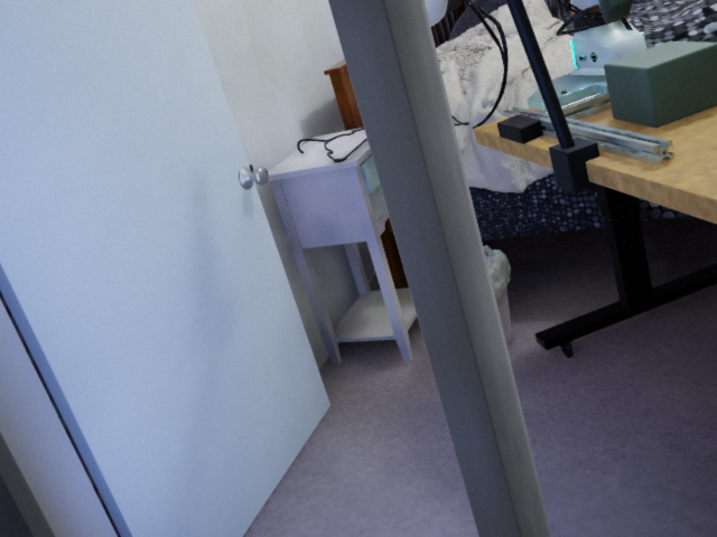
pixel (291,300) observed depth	2.28 m
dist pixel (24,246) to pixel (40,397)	0.28 m
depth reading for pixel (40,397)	1.48 m
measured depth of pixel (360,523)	1.91 m
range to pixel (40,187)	1.50 m
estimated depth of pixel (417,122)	0.85 m
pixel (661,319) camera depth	2.38 m
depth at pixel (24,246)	1.45 m
